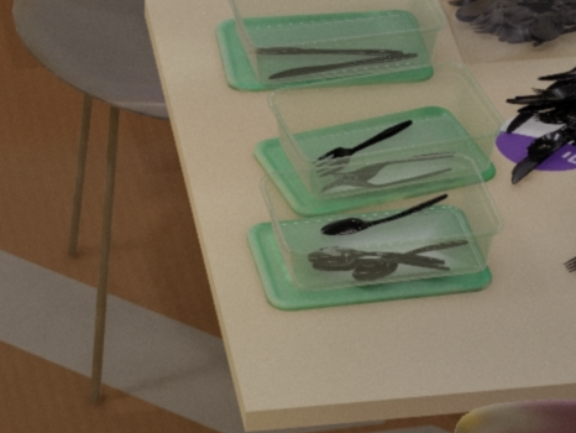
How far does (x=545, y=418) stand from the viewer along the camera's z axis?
100.49 inches

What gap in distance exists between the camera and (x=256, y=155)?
342.0 centimetres

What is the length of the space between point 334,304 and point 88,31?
1059mm

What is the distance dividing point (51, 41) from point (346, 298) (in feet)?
3.33

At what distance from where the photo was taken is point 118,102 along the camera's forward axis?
3972mm

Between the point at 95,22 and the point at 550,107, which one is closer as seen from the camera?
the point at 550,107

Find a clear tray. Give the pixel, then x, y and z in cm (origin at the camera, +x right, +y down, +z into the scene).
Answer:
[304,42], at (1.9, -19.4, 350.0)

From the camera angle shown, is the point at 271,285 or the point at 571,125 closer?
the point at 271,285

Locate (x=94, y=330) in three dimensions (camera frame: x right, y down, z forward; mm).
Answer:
(-260, 154, 4212)

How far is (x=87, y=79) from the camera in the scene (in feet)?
13.16

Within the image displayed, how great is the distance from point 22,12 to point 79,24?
77mm

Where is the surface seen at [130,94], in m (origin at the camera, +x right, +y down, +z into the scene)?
(-0.201, -0.155, 4.001)

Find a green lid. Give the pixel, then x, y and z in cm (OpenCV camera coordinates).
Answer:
[268,260], at (-2.0, 4.6, 326.1)

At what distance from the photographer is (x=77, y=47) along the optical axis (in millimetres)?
4101

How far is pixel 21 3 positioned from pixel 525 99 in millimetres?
954

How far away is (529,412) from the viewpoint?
2552 millimetres

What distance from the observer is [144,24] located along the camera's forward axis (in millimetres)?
4205

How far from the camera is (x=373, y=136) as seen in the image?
135.33 inches

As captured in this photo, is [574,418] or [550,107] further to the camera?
[550,107]
